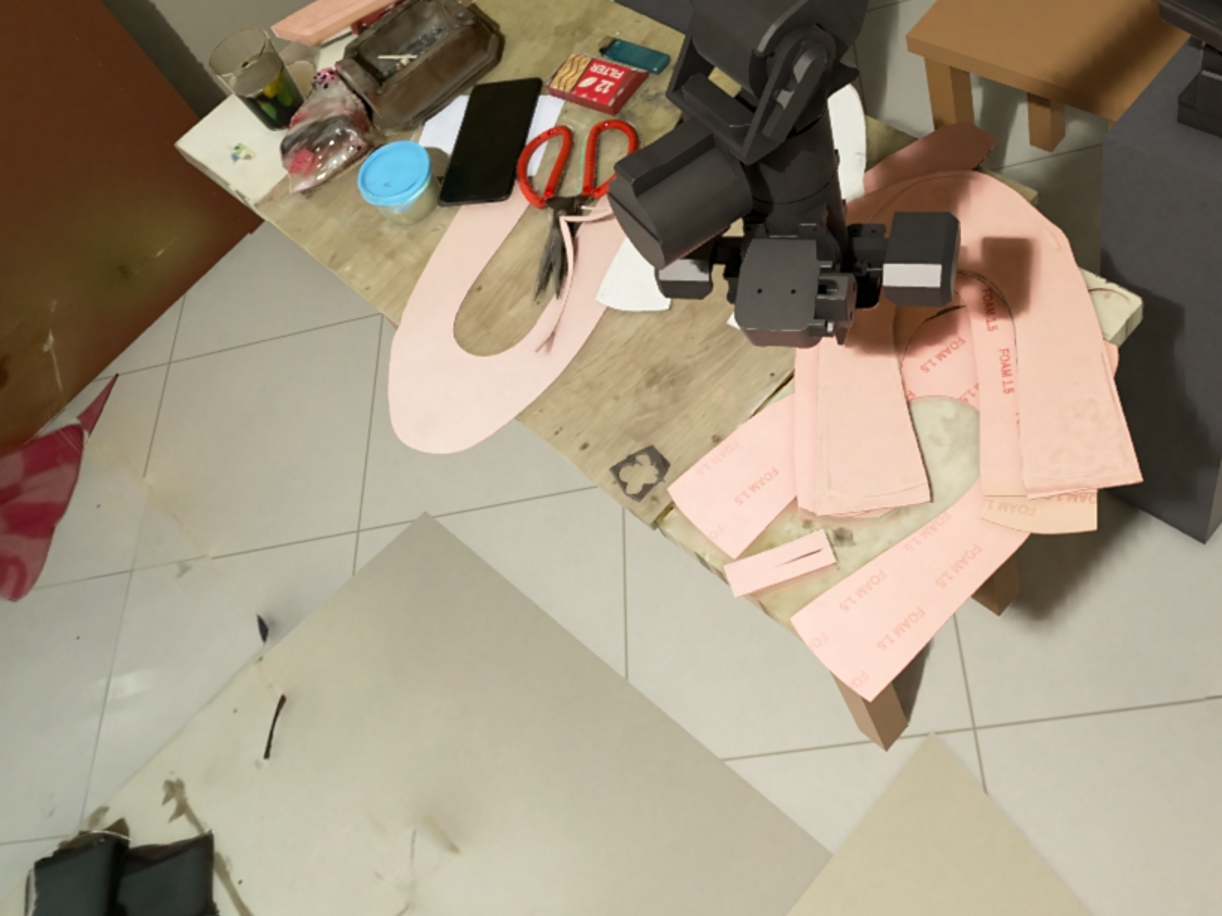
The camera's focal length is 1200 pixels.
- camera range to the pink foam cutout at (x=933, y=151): 101.0 cm
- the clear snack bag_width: 10.4 cm
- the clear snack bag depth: 121.2 cm
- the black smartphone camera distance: 117.3 cm
